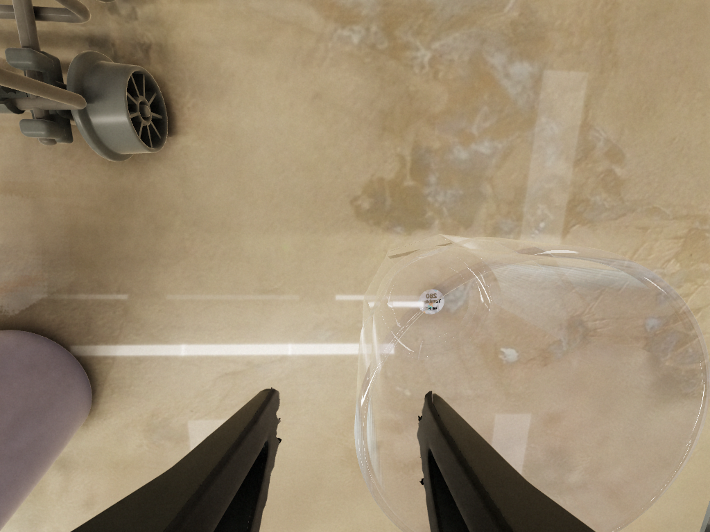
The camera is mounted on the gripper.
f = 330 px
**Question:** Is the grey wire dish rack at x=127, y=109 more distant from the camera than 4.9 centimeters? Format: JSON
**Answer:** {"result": true}

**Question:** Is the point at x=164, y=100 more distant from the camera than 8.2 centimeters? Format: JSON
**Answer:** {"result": true}

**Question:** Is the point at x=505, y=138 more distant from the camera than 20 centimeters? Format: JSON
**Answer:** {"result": false}

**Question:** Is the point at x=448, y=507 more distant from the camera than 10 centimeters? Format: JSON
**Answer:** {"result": false}

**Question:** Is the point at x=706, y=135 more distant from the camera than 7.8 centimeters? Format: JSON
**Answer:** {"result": true}

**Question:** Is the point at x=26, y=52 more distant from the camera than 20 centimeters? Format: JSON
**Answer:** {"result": false}

